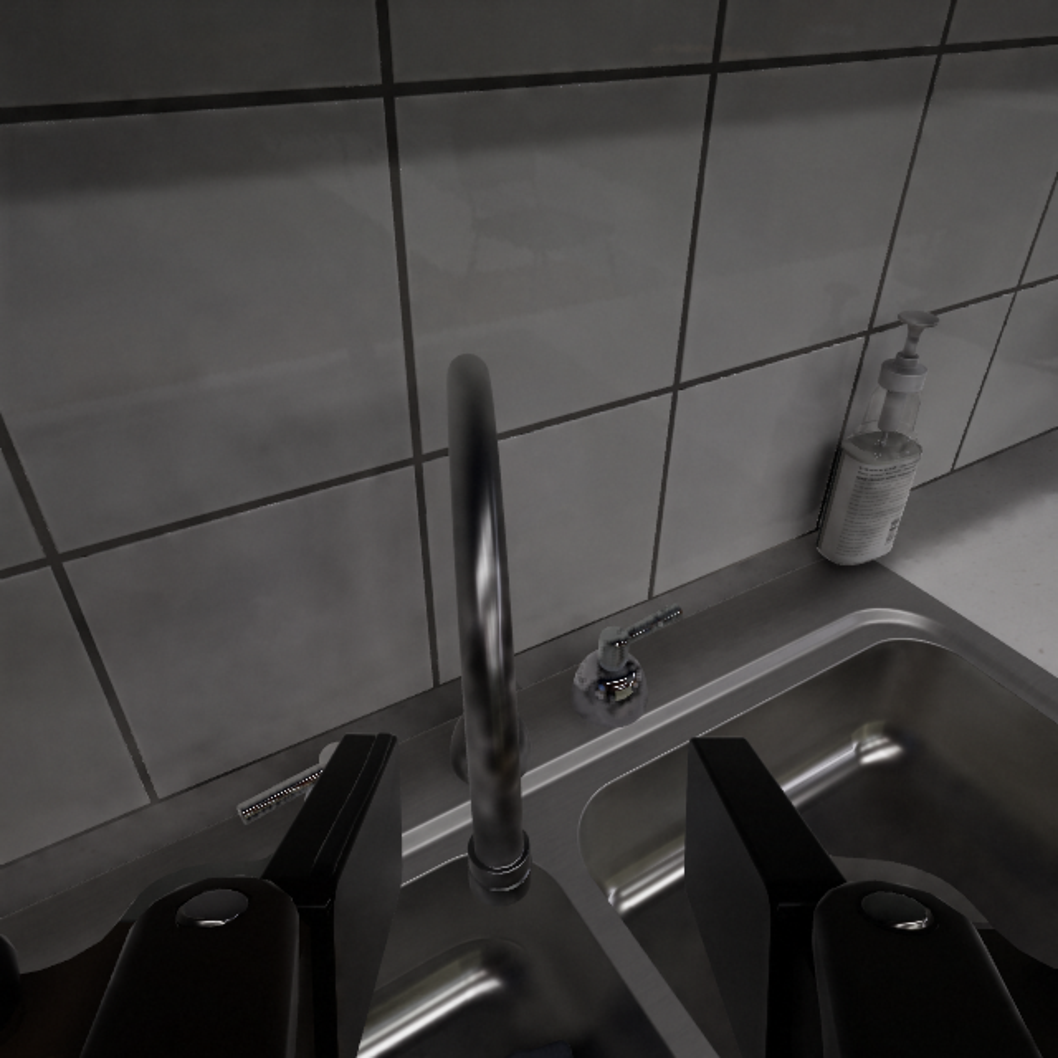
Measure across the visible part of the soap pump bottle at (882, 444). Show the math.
Physical span: about 22.5 cm
Endpoints: (844, 565), (924, 312)
Apparent span = sqrt((924 - 844)^2 + (565 - 312)^2) = 265 px
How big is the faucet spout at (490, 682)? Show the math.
Physical span: about 19.1 cm
Endpoints: (476, 355), (501, 905)
Apparent span = sqrt((501 - 476)^2 + (905 - 355)^2) = 551 px
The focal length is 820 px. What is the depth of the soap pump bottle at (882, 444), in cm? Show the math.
Distance from the camera = focal length * physical span / apparent span = 820 * 22.5 / 265 = 69.6 cm
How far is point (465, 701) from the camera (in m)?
0.25
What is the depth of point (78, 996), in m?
0.06
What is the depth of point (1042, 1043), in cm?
5.6
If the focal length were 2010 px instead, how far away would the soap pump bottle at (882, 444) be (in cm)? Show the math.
Distance from the camera = focal length * physical span / apparent span = 2010 * 22.5 / 265 = 170.7 cm
